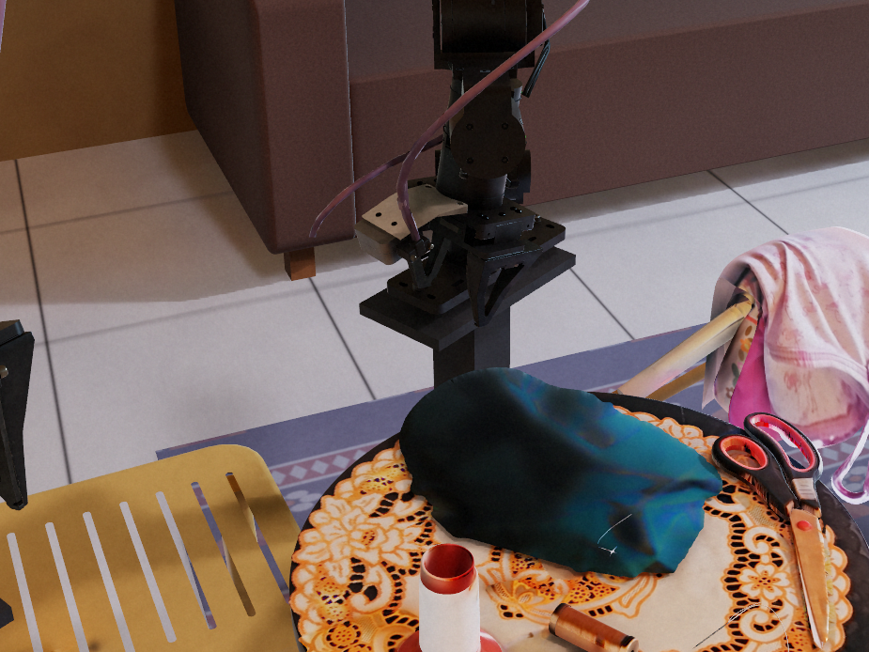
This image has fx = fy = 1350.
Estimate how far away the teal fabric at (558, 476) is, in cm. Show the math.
Actual size ≈ 26.4 cm
Edges: (402, 426), (703, 523)
Apparent size = √((703 - 402)² + (523 - 426)²) = 316 px
Depth = focal length × actual size / apparent size = 1350 × 26.4 / 316 = 112.8 cm
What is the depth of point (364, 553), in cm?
100.3
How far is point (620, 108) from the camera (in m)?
2.769
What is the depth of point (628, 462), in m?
1.086
